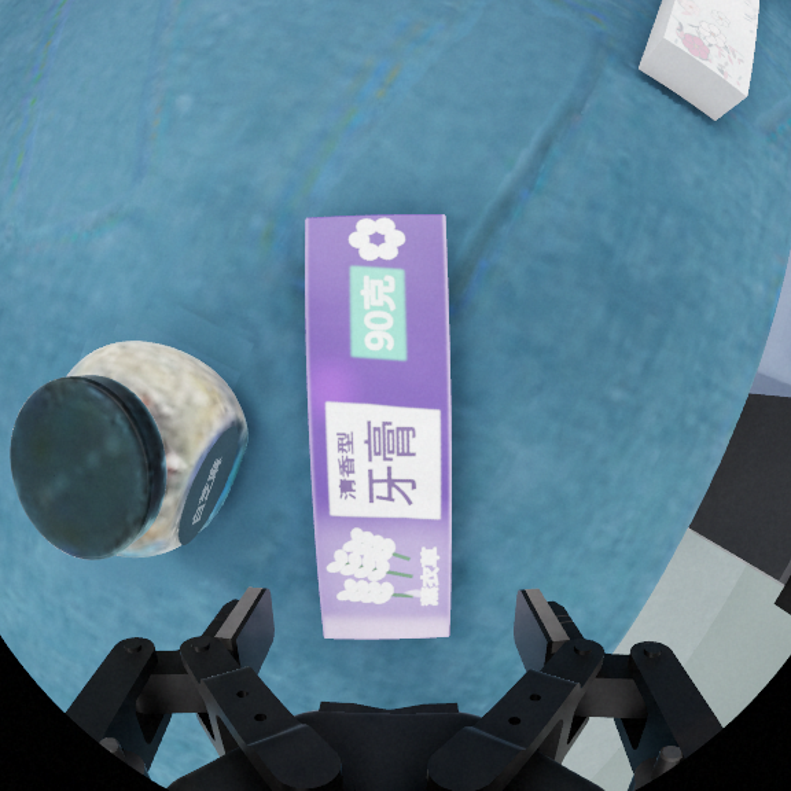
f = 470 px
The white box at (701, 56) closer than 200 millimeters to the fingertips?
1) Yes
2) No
2
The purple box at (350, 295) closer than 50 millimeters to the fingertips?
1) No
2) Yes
1
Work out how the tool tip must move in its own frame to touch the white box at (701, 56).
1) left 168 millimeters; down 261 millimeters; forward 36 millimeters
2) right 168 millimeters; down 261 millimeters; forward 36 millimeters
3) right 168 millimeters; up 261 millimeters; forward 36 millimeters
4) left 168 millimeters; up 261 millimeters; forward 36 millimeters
3
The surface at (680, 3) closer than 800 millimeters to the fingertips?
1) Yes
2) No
1
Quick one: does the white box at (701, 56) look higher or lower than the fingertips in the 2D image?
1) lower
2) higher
2
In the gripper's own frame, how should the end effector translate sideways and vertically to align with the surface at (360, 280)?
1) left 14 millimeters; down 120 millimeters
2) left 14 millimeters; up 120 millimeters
2
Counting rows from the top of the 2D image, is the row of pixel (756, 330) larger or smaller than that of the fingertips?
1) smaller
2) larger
1
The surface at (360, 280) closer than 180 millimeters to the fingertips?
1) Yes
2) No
1
